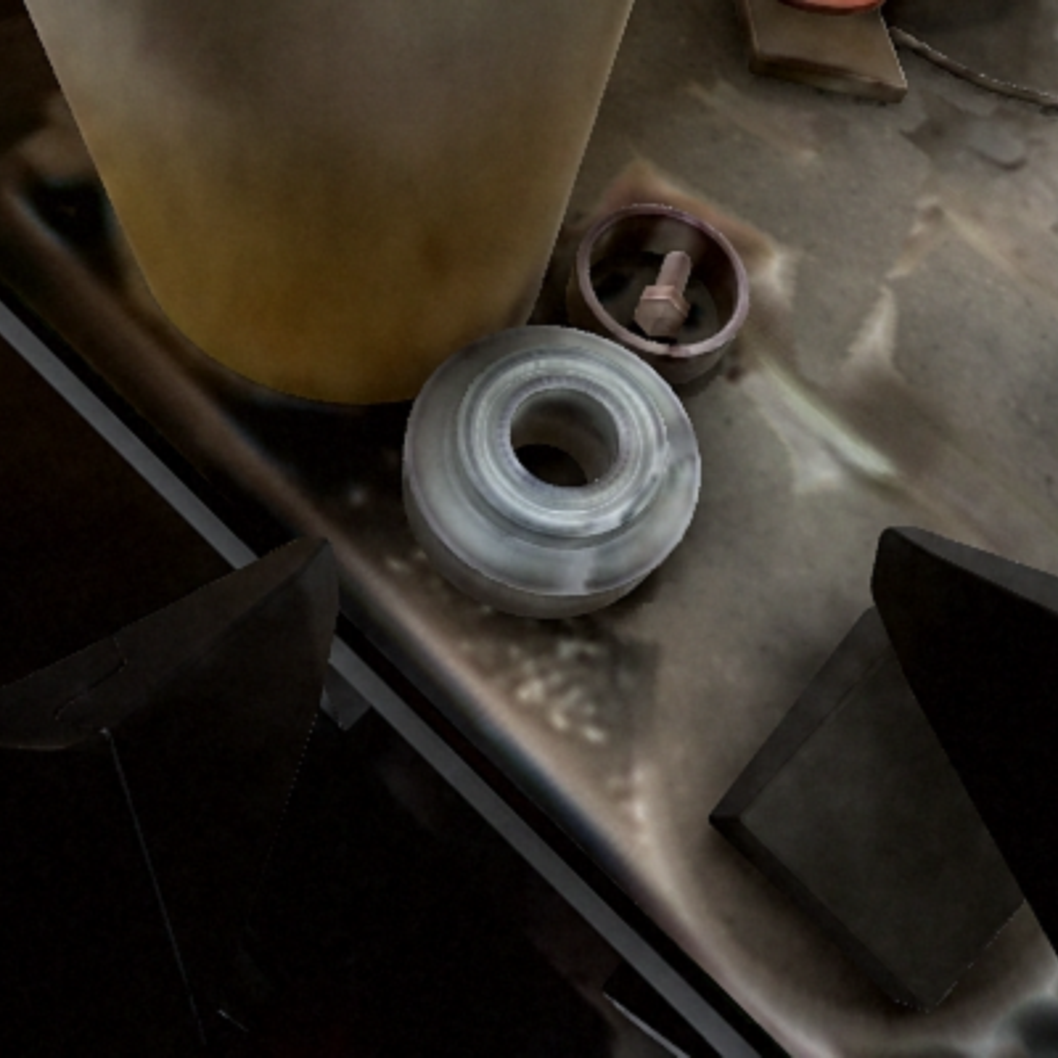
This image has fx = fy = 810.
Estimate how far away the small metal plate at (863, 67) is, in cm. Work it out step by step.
True size: about 3.9 cm
Opposite edges: (743, 44), (896, 56)
Size in pixels = sqrt((896 - 743)^2 + (56 - 44)^2) = 153 px
Depth = focal length * true size / size in pixels = 810 * 3.9 / 153 = 20.6 cm
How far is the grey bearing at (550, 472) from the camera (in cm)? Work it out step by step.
True size: about 4.9 cm
Opposite edges: (402, 472), (700, 472)
Size in pixels = 700 - 402 = 298 px
Depth = focal length * true size / size in pixels = 810 * 4.9 / 298 = 13.3 cm
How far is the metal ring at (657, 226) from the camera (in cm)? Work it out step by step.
True size: about 3.5 cm
Opposite edges: (582, 240), (737, 333)
Size in pixels = sqrt((737 - 582)^2 + (333 - 240)^2) = 181 px
Depth = focal length * true size / size in pixels = 810 * 3.5 / 181 = 15.7 cm
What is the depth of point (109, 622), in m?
0.62
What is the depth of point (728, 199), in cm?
18.1
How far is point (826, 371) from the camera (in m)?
0.17
